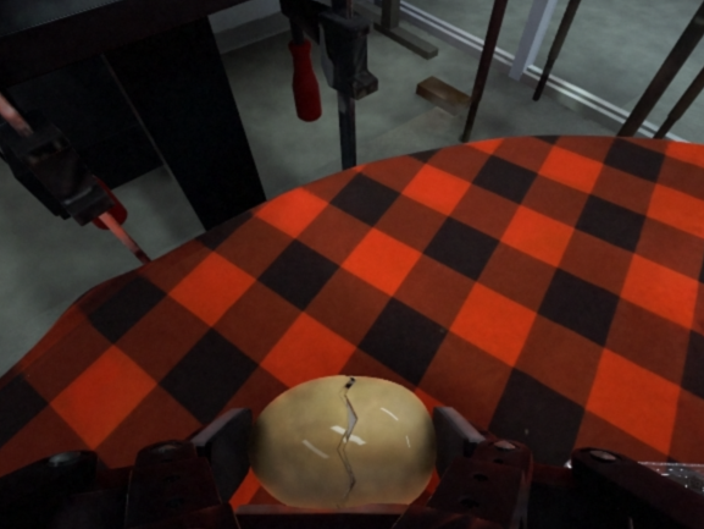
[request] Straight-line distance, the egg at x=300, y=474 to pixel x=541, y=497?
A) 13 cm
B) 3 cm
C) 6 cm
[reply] C
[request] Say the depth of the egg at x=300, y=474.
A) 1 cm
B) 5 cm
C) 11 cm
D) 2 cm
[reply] C
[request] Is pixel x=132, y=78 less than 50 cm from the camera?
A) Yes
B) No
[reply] A
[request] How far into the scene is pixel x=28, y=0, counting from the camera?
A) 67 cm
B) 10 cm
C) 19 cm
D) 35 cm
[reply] C
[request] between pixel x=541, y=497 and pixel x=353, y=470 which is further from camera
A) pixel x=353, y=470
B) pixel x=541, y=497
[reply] A
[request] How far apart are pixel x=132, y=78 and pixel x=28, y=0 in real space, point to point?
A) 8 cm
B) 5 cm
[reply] A
